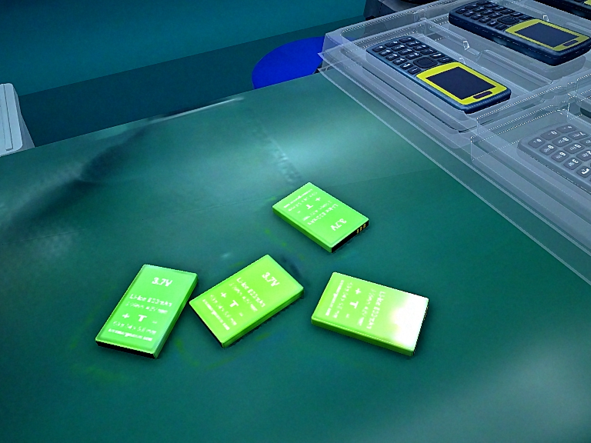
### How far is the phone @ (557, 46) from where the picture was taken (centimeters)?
39.8 cm

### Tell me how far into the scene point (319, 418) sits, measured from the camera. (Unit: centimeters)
22.0 cm

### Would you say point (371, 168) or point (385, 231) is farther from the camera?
point (371, 168)

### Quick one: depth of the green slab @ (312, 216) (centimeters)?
30.7 cm

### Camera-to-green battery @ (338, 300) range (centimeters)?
25.9 cm

